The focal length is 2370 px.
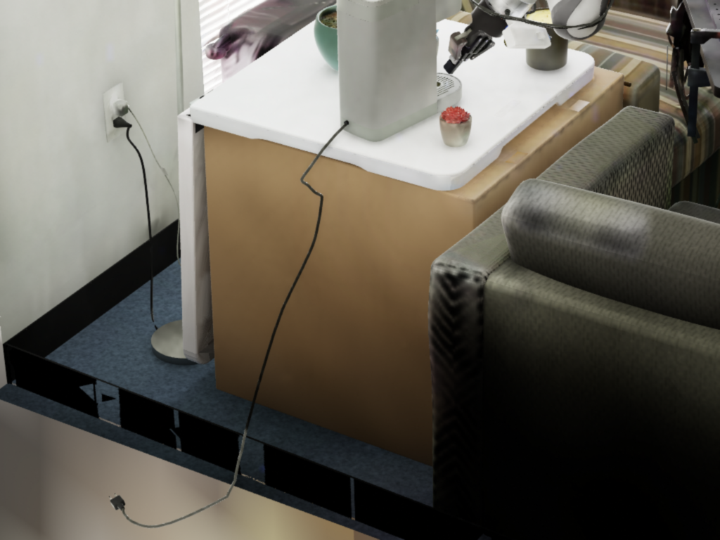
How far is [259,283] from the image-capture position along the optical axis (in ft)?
15.69

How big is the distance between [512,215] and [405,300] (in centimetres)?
49.8

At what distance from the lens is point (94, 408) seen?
4.93m

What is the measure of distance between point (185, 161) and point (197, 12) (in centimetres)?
67.9

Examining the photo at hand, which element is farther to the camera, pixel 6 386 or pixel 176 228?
pixel 176 228

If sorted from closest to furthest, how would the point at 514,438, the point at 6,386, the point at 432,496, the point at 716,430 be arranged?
the point at 716,430
the point at 514,438
the point at 432,496
the point at 6,386

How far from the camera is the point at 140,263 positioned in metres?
5.36

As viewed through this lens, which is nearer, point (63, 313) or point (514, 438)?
point (514, 438)

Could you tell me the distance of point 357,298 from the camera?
4.65 meters

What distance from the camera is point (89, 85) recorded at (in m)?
5.03

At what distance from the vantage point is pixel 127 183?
5.25 meters

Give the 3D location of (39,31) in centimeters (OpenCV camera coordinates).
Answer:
(-65.3, -48.6, 483.7)

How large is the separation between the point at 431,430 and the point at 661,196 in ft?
2.15

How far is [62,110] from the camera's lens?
16.309 ft

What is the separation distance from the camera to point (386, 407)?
4.74 metres

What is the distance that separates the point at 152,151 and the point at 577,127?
1.05 m

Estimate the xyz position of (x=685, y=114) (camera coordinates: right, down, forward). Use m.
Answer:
(0.685, -0.327, 4.981)
